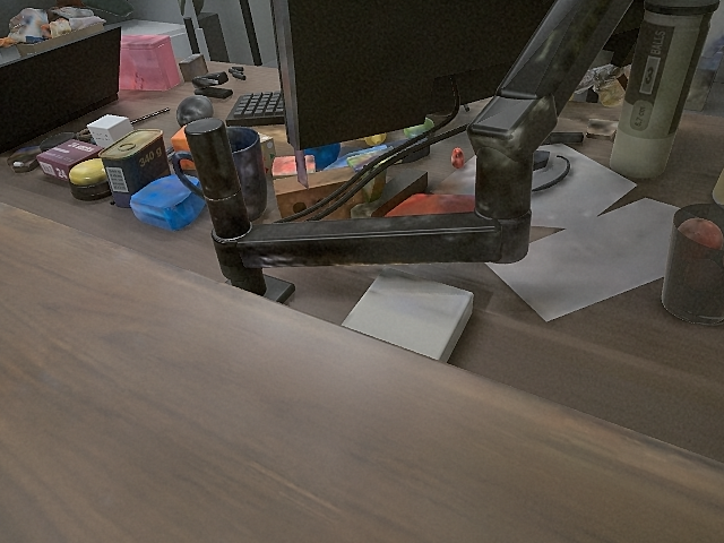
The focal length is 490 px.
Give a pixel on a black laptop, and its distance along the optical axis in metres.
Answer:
(68,75), 0.960 metres

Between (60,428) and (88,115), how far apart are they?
938 millimetres

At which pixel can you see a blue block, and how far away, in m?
[166,194], 0.689 m

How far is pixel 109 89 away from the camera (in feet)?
3.564

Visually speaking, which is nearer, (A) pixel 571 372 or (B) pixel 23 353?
(B) pixel 23 353

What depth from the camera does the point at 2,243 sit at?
0.512 meters

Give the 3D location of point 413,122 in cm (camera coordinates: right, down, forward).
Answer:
(6.1, -17.6, 57.7)

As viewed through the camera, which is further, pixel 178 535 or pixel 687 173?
pixel 687 173

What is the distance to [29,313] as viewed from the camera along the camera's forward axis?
42.2 cm

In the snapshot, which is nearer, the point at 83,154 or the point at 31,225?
the point at 31,225

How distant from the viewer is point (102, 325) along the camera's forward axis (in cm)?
40.3

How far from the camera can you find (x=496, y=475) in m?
0.277

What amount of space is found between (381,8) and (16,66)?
0.731 m

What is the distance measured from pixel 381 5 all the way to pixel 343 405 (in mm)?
366

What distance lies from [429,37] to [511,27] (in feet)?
0.341

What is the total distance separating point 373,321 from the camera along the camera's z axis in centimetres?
47.1

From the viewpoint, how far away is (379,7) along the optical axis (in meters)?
0.458

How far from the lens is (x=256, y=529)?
0.266 m

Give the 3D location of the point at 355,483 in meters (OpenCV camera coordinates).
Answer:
(-0.003, 0.122, 0.281)
